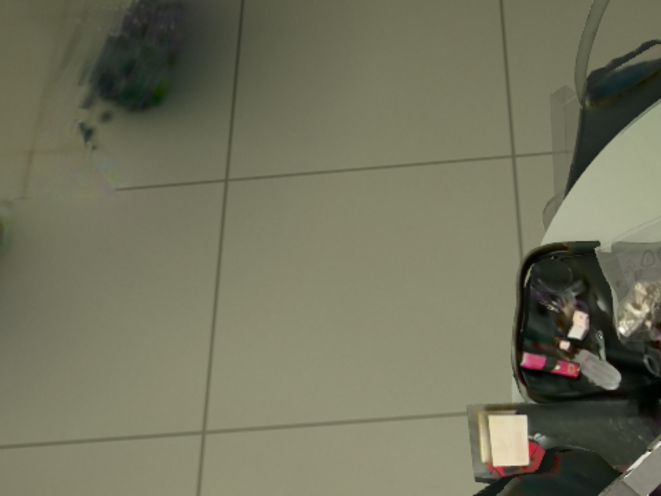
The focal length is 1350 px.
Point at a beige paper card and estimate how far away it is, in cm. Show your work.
Position in the image: (515, 453)
Edge pixels: (490, 440), (528, 440)
Span in the image = 528 − 490 = 38 px
Physical span ≈ 4.3 cm
Distance = focal length × physical span ÷ span in the image = 1350 × 4.3 ÷ 38 = 152.8 cm
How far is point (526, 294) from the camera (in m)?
1.670
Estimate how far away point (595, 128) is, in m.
1.935
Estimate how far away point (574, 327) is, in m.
1.615
